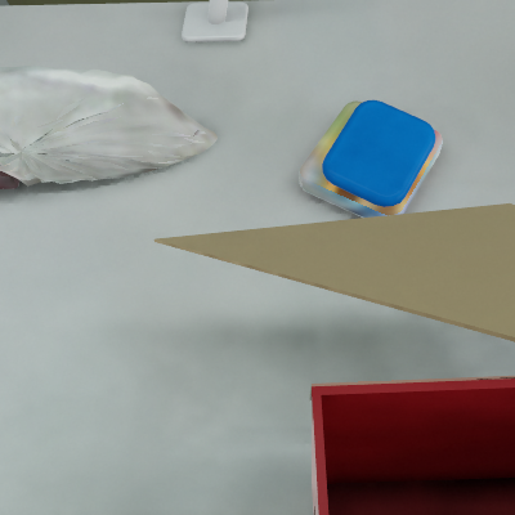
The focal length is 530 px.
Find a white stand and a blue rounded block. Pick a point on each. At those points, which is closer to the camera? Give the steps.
White stand: pixel (216, 28), depth ≈ 65.3 cm
Blue rounded block: pixel (392, 153), depth ≈ 49.3 cm
Depths: 49.3 < 65.3
Closer to the camera: blue rounded block
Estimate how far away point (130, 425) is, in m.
0.43
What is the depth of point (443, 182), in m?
0.53
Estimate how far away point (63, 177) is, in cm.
53.2
